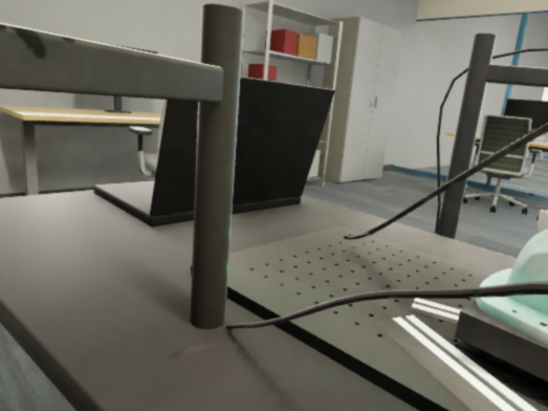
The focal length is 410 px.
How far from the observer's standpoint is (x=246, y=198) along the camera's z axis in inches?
30.10

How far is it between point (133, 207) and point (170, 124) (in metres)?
0.18

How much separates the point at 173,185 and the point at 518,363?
50.5cm

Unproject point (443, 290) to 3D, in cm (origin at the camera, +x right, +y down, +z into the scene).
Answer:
(7.2, 3.6, 17.0)

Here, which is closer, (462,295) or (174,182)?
(462,295)

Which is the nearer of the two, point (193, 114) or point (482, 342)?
point (482, 342)

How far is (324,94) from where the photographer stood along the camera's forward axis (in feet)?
2.49

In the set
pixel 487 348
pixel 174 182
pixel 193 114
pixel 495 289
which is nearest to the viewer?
pixel 495 289

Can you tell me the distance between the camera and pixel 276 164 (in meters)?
0.77

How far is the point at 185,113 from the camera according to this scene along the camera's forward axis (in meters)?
0.59

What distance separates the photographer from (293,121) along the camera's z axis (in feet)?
2.44

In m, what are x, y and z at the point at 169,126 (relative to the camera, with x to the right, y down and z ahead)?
(-0.149, -0.113, 0.587)

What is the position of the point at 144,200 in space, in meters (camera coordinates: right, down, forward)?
(-0.229, -0.009, 0.732)

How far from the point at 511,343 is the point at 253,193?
52.9 cm

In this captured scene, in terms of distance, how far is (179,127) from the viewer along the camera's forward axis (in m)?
0.60

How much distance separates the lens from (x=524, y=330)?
1.007 ft

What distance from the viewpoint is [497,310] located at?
1.069 ft

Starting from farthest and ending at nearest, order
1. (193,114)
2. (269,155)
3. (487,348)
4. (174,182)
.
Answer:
(269,155), (174,182), (193,114), (487,348)

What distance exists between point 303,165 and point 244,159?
156mm

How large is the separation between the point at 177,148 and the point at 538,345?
503 millimetres

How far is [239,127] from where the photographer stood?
0.67m

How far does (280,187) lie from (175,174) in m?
0.24

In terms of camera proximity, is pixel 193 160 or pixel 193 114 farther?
pixel 193 160
